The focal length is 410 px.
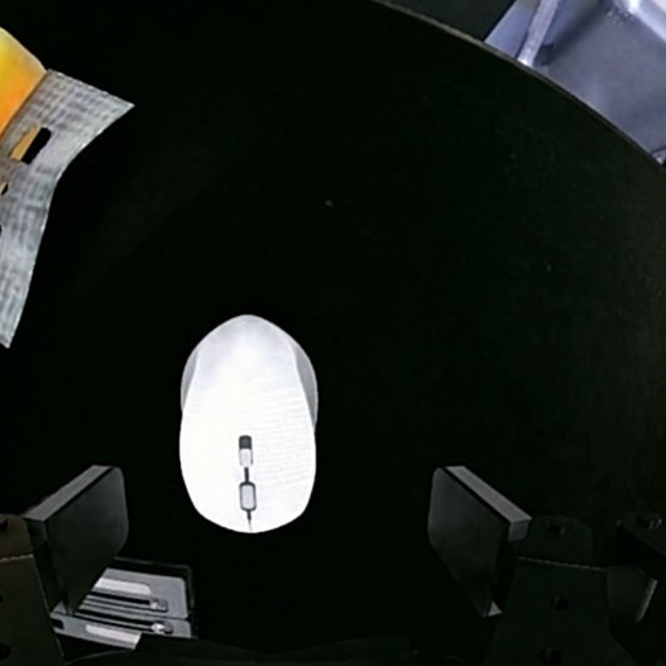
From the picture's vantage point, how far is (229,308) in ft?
0.613

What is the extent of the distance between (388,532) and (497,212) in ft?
0.591

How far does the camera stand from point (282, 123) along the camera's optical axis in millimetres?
190

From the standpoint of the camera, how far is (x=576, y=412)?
0.217 m

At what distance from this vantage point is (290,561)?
0.192 metres

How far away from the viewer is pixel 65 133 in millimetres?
134

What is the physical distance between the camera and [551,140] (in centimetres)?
21.3

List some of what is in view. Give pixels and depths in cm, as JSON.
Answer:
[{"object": "white wireless mouse", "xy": [268, 441], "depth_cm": 16.1}]

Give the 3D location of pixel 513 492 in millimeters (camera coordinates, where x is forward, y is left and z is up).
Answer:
(211, -107, -89)

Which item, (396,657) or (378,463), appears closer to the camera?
(396,657)

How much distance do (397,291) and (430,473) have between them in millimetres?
95

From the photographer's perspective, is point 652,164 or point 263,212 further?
point 652,164

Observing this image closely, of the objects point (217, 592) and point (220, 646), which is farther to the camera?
point (217, 592)

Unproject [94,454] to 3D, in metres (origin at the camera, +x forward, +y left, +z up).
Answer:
(0.177, 0.120, -0.061)

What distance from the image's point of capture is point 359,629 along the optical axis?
19.9 centimetres

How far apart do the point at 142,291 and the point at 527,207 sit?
0.210 meters

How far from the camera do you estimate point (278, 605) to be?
19.2 cm
